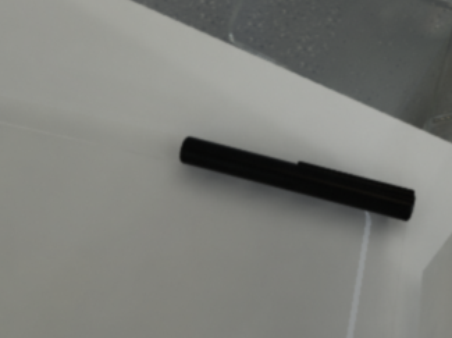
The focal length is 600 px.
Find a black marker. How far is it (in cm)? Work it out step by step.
Location: (404, 205)
Edges: (180, 147), (414, 206)
Span in the image = √((414 - 180)² + (206 - 147)²) = 241 px
Real span ≈ 7.5 cm
Distance = focal length · real span / span in the image = 600 · 7.5 / 241 = 18.7 cm
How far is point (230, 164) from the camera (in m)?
0.186
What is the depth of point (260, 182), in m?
0.188
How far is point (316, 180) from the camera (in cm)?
18.4
